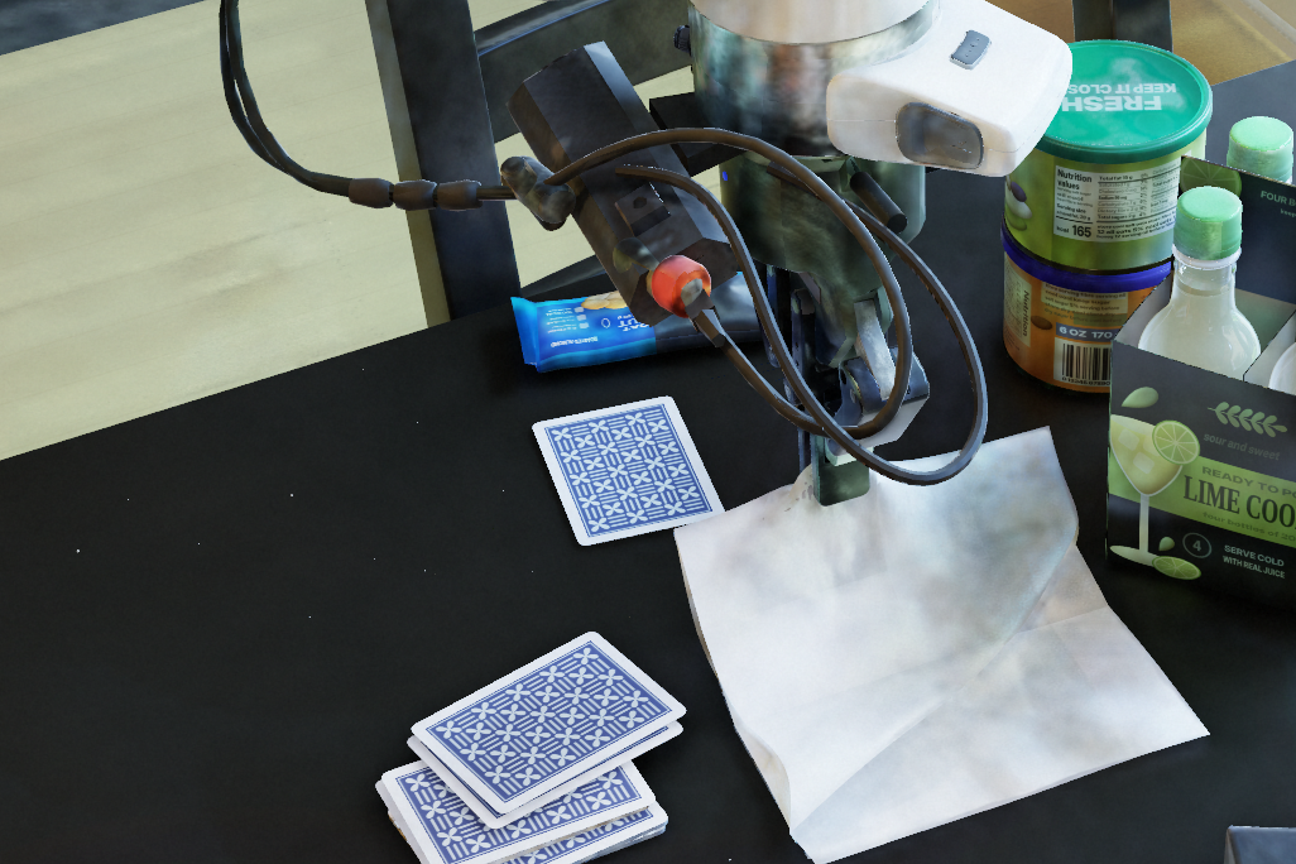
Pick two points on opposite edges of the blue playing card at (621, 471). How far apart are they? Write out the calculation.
Physical span ≈ 6.3 cm
Opposite edges: (555, 485), (698, 455)
Span in pixels = √((698 - 555)² + (485 - 455)²) = 146 px
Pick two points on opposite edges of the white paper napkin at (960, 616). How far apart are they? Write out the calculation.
Physical span ≈ 16.0 cm
Opposite edges: (723, 697), (1090, 572)
Span in pixels = √((1090 - 723)² + (697 - 572)²) = 388 px
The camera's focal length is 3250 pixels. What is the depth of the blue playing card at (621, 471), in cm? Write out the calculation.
Distance from the camera = focal length · physical span / span in pixels = 3250 · 6.3 / 146 = 140.2 cm
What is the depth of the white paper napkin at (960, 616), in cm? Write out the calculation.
Distance from the camera = focal length · physical span / span in pixels = 3250 · 16.0 / 388 = 134.0 cm
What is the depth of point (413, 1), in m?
1.419
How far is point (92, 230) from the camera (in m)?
2.869
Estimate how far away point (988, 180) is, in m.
1.547
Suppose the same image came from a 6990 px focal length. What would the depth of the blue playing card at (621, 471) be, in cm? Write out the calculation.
Distance from the camera = focal length · physical span / span in pixels = 6990 · 6.3 / 146 = 301.6 cm
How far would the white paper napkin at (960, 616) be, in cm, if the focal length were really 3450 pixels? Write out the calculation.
Distance from the camera = focal length · physical span / span in pixels = 3450 · 16.0 / 388 = 142.3 cm
